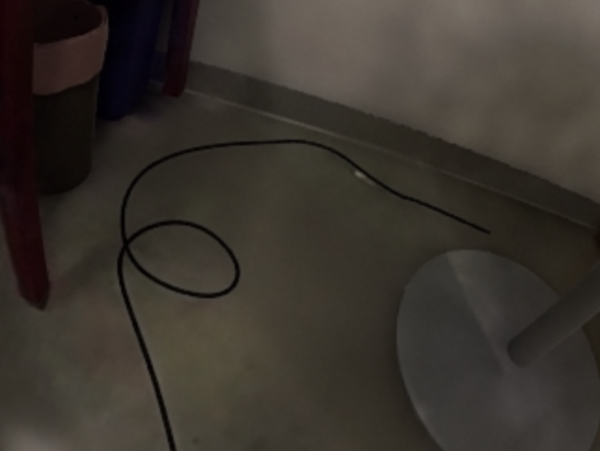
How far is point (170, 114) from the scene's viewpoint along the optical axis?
1.040m

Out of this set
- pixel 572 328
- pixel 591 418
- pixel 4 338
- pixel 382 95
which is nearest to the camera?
pixel 4 338

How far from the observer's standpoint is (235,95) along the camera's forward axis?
1.130 metres

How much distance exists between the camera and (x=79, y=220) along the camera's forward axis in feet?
2.413

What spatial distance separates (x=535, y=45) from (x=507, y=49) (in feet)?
0.275

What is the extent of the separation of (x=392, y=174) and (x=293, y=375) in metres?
0.672

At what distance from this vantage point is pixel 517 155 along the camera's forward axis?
115.2cm

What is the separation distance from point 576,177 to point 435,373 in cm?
92.2

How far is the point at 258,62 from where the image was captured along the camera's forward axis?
1051mm

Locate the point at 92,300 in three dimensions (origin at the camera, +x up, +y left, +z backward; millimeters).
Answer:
(-137, 353, -641)

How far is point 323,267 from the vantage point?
2.775 feet

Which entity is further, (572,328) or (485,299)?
(485,299)

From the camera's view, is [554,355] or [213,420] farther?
[554,355]

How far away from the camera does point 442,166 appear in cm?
121.7

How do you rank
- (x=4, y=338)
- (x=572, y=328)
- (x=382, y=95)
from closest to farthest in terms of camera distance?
(x=4, y=338), (x=572, y=328), (x=382, y=95)

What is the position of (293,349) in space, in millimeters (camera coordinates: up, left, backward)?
(-217, 10, -702)

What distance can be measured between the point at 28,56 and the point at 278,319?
0.577 m

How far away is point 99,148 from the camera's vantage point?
0.881m

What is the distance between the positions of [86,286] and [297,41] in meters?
0.773

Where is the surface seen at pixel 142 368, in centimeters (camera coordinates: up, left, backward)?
(-23.1, 24.4, -59.7)

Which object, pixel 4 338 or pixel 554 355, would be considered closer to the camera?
pixel 4 338

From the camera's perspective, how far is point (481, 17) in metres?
0.879

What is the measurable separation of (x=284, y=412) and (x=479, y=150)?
94.1cm
